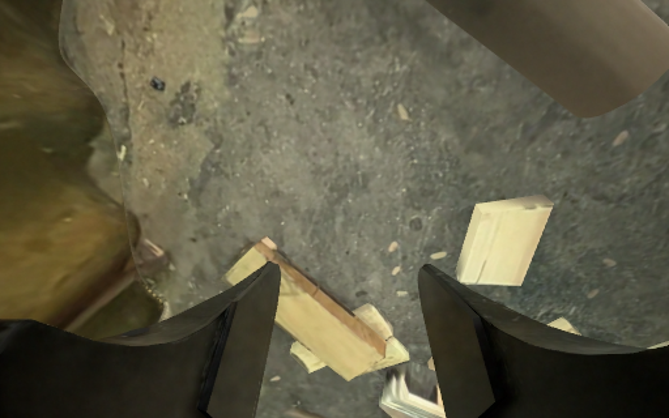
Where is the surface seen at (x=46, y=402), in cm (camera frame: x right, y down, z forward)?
(-3.4, 2.3, 3.7)

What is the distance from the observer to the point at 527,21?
112 millimetres

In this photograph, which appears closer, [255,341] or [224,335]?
[224,335]

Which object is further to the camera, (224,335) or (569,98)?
(569,98)

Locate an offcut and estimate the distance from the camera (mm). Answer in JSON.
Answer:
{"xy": [494, 248], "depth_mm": 171}

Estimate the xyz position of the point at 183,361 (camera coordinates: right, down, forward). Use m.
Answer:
(-0.032, 0.033, 0.068)

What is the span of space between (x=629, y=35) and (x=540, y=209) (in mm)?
78

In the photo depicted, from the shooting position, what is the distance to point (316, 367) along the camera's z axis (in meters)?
0.234

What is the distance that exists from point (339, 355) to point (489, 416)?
132 millimetres

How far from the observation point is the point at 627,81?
0.114 m

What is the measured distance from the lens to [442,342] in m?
0.113

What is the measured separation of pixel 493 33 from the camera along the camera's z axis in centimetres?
12.1

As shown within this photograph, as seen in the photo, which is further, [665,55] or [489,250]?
[489,250]

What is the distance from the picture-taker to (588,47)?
111 mm

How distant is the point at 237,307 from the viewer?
9.2cm

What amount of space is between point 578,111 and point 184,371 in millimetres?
168

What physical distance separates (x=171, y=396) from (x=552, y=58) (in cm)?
15.8

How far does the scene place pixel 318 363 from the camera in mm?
232
